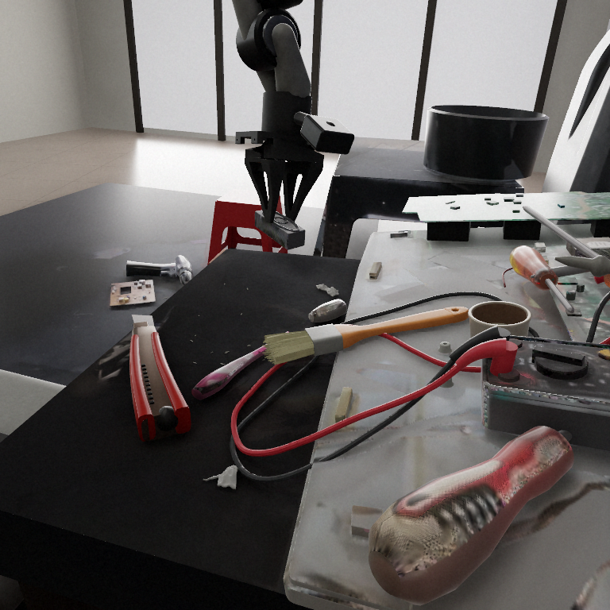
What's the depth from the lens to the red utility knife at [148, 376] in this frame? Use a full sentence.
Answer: Relative to the camera, the red utility knife at [148, 376] sits at a depth of 39.2 cm.
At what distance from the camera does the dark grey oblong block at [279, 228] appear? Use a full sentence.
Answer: The range from the camera to the dark grey oblong block at [279, 228] is 61.7 cm.
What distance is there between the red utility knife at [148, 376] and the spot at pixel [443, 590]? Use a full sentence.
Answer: Measured in 3D, the distance from the red utility knife at [148, 376] to the spot at pixel [443, 590] is 26.0 cm.
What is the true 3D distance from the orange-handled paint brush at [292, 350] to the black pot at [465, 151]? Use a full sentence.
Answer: The orange-handled paint brush at [292, 350] and the black pot at [465, 151] sit about 112.3 cm from each other.
